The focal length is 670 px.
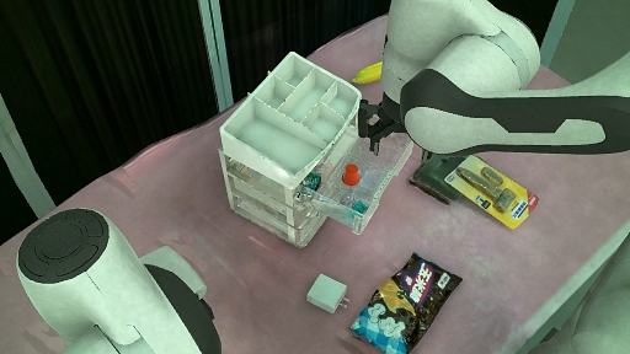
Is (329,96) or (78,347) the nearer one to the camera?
(78,347)

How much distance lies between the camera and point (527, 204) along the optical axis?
127.0 centimetres

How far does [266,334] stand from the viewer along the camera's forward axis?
3.692 ft

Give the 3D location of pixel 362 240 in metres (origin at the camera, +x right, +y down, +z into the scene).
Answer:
(0.087, 0.116, 1.230)

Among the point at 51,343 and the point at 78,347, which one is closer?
the point at 78,347

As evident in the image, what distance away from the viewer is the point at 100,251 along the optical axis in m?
0.49

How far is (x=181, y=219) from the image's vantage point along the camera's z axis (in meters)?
1.25

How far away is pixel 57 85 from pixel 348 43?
0.66m

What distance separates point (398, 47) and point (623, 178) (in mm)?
751

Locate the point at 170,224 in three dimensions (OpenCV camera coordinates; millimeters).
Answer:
(-268, 88, 1249)

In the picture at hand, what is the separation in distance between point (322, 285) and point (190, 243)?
0.854 ft

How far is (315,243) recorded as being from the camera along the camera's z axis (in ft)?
4.02

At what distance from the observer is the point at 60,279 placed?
1.573 ft

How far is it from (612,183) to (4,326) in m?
1.14

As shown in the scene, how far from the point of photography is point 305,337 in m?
1.12

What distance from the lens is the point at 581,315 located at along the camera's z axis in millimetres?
778

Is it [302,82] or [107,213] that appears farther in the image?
[107,213]
